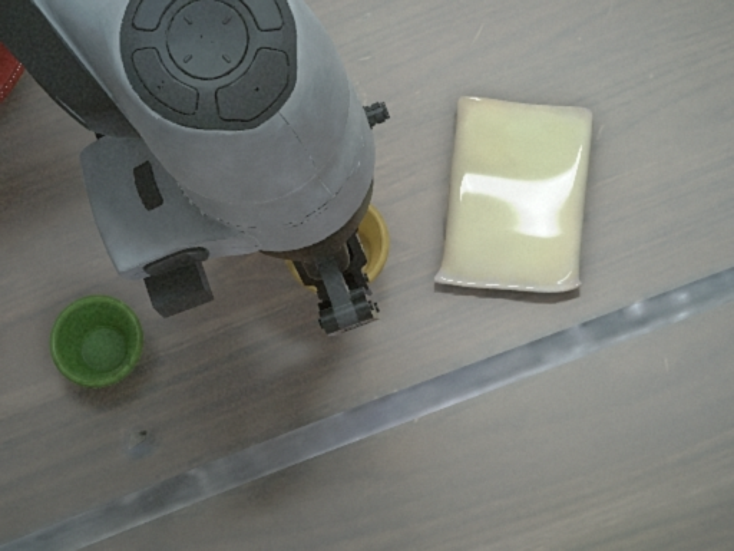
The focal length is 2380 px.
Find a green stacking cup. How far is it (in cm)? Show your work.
Pixel: (83, 342)
Edge pixels: (50, 341), (143, 341)
Apparent span = 143 - 50 = 93 px
True span ≈ 5.0 cm
Distance = focal length × true span / apparent span = 2380 × 5.0 / 93 = 128.0 cm
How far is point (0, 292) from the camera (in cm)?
131.2
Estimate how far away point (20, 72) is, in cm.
128.4
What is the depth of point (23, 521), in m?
1.279
